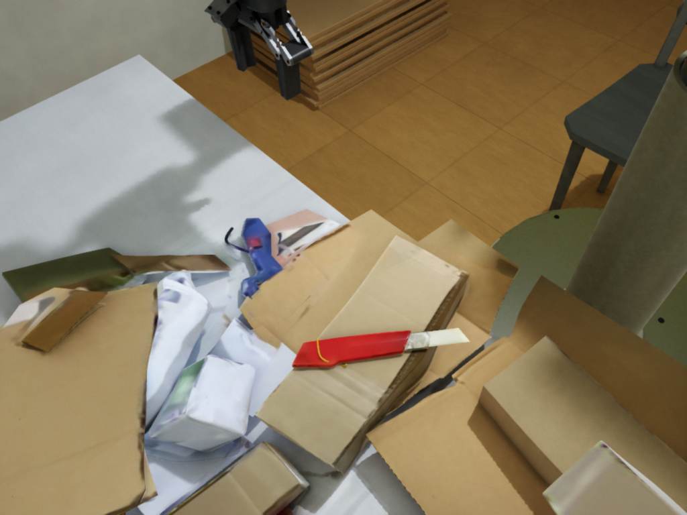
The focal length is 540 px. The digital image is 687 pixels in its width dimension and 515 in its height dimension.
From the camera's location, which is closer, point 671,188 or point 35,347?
point 35,347

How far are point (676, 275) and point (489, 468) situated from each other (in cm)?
53.9

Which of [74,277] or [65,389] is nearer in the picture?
[65,389]

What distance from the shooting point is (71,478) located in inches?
17.89

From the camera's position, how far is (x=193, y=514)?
0.53 m

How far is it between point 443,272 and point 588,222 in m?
0.82

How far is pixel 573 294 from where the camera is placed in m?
1.04

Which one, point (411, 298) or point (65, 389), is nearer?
point (65, 389)

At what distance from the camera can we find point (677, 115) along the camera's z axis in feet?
2.23

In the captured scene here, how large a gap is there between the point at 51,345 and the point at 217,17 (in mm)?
380

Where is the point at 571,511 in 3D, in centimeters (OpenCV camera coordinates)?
(15.6, 17.4, 37.2)

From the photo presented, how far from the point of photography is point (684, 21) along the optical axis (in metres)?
1.38

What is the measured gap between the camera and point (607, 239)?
886mm

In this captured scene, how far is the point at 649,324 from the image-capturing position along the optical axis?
1.14m

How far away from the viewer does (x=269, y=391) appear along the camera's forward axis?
2.022 ft

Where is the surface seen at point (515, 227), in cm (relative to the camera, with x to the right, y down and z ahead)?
(41.6, -7.2, 131.8)

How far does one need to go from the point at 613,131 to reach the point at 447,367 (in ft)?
3.29

